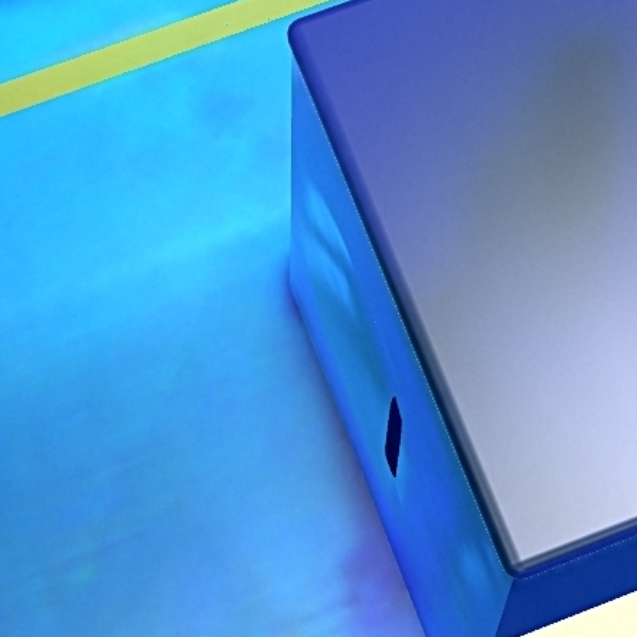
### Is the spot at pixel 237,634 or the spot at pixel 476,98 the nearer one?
The spot at pixel 476,98.

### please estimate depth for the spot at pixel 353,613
118.0 centimeters.

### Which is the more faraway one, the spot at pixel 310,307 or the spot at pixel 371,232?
The spot at pixel 310,307.

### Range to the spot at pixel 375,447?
107.0 centimeters.

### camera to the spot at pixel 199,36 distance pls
136.7 centimeters.

